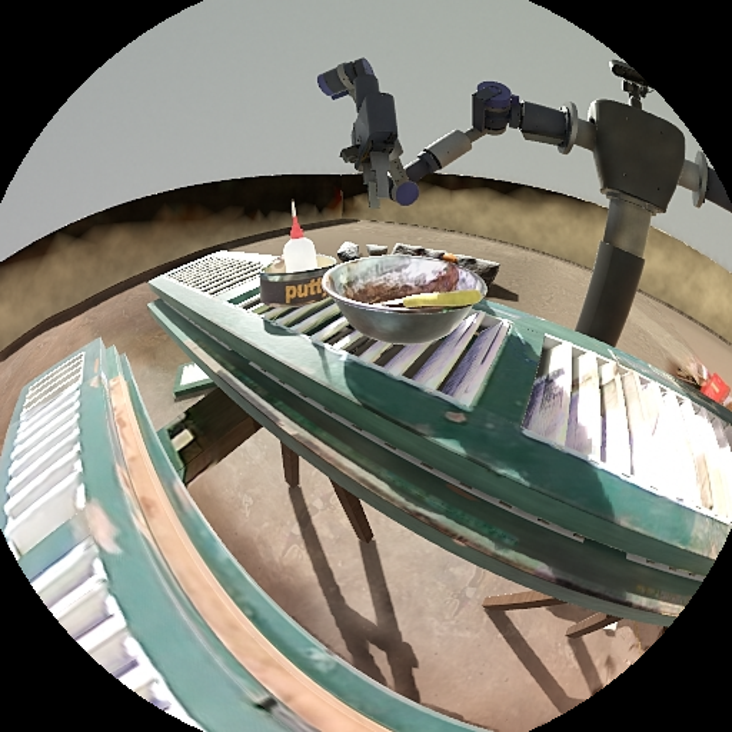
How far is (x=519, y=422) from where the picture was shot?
0.232 metres

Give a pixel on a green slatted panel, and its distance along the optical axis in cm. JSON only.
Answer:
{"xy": [556, 558], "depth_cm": 15.4}

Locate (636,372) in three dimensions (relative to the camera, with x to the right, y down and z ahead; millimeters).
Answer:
(407, 10, 272)

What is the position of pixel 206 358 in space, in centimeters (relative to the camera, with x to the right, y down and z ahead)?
(-26.4, -1.3, 40.4)

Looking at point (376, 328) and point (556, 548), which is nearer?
point (556, 548)

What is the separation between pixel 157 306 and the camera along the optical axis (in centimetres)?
62.5

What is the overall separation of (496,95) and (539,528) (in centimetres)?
87.5

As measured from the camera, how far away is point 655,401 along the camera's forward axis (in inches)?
8.99

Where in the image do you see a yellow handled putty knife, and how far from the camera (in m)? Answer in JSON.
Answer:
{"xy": [441, 299], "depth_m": 0.265}

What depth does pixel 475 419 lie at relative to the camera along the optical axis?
23.9 centimetres

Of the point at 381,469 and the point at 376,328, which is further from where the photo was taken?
the point at 376,328

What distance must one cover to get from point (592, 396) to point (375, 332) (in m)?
0.275

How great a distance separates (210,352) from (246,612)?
1.271 feet

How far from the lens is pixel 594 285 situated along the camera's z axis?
589mm

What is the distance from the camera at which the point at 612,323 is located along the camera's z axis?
0.566 metres

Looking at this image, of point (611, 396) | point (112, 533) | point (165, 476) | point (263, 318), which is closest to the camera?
point (112, 533)

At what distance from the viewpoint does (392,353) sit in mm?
395

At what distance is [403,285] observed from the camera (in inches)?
17.41

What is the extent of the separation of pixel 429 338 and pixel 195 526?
13.96 inches
